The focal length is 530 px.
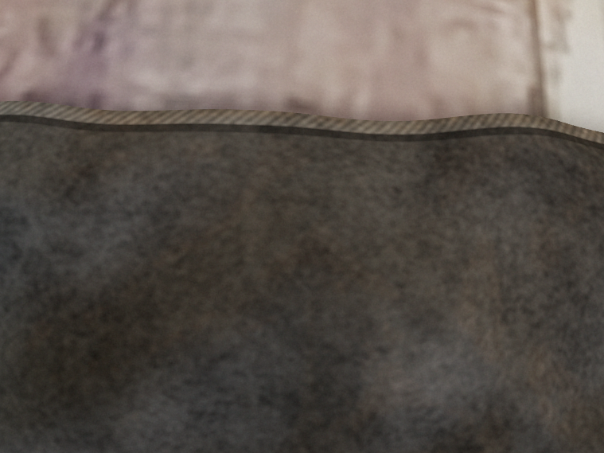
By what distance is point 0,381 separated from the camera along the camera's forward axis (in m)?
0.087

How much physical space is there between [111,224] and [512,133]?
87 mm

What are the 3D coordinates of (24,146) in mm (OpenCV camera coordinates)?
(-57, -17, 97)

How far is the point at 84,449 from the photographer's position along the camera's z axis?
8.6cm

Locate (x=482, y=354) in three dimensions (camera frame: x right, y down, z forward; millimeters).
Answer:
(35, 24, 94)

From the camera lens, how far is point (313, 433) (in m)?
0.094

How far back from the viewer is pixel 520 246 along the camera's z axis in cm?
10.4

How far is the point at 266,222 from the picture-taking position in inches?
3.90

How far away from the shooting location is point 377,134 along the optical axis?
109 mm

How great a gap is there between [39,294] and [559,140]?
11.6cm

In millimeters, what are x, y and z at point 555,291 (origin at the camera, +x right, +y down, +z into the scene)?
(54, 13, 102)

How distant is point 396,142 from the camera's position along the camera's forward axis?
4.27 inches

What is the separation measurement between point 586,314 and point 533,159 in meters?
0.036

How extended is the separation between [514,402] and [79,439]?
83mm

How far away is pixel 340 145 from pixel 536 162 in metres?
0.044

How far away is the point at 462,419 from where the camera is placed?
93 millimetres

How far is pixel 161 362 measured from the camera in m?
0.088

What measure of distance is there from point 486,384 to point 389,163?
0.048 m
